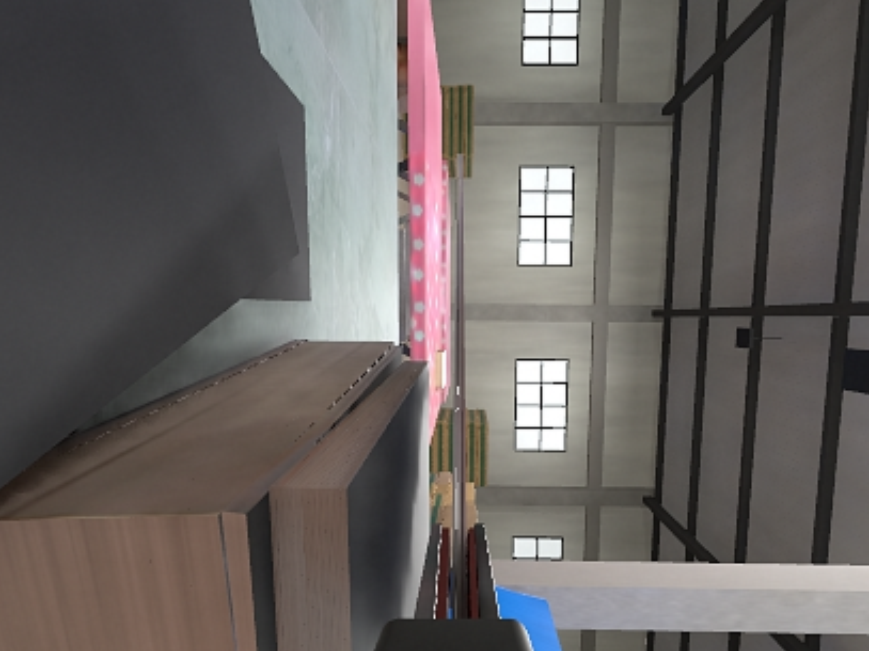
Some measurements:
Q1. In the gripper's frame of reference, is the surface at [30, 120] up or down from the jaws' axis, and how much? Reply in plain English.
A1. In the wrist camera image, the vertical offset of the surface at [30, 120] from the gripper's pointing line is 155 millimetres up.

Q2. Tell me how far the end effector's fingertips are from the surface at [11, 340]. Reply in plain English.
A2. The gap between the jaw tips and the surface at [11, 340] is about 188 millimetres.

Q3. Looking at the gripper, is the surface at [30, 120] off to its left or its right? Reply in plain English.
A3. With the gripper as reference, the surface at [30, 120] sits to the left.

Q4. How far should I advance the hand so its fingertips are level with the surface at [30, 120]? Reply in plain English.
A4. Depth-wise, along the approach, the surface at [30, 120] lies in front of the fingers by 56 millimetres.

